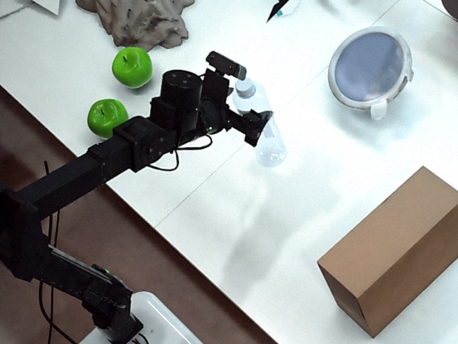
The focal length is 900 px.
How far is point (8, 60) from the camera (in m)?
1.926
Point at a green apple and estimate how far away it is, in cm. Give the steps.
Location: (128, 70)
Opposite edges: (111, 67), (152, 67)
Apparent size = 152 - 111 = 41 px
Real size: about 8.0 cm
Distance = focal length * real size / apparent size = 900 * 8.0 / 41 = 175.6 cm
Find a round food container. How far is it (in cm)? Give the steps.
Location: (377, 69)
Opposite edges: (343, 104), (398, 33)
Apparent size = sqrt((398 - 343)^2 + (104 - 33)^2) = 90 px
Real size: about 16.3 cm
Distance = focal length * real size / apparent size = 900 * 16.3 / 90 = 163.0 cm
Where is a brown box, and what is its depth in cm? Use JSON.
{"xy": [378, 284], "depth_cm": 137.6}
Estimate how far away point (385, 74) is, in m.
1.625
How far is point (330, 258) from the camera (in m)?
1.390
